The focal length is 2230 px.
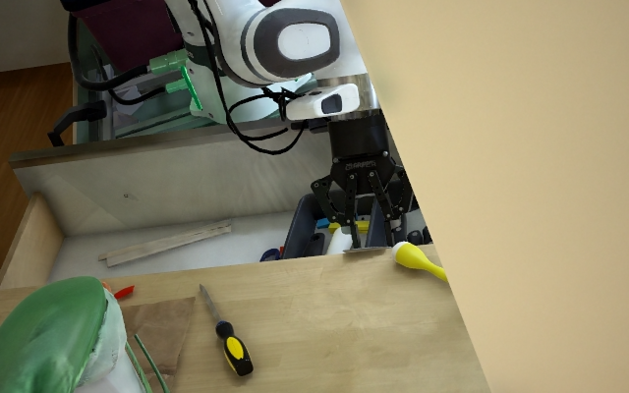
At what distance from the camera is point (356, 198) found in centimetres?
285.1

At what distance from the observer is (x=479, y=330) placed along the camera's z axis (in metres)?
1.802

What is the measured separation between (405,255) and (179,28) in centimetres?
75.3

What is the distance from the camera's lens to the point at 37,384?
2.385 meters

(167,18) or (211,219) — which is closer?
(211,219)

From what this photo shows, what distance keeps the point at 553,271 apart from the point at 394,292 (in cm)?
94.7

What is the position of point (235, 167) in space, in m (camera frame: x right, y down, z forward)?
(-0.111, -0.041, 3.144)

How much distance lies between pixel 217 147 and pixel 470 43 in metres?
1.542

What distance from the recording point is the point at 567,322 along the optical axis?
1776mm

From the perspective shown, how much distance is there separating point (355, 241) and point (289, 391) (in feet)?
0.986

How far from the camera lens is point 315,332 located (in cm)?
267.2

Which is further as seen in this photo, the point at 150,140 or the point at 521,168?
the point at 150,140

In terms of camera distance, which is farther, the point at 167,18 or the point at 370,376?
the point at 167,18

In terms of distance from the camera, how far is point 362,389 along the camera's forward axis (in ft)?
8.438

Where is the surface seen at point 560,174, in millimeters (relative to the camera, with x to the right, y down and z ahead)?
(184, -17, 1671)

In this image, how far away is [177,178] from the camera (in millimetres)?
3180

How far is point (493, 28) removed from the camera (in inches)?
62.60
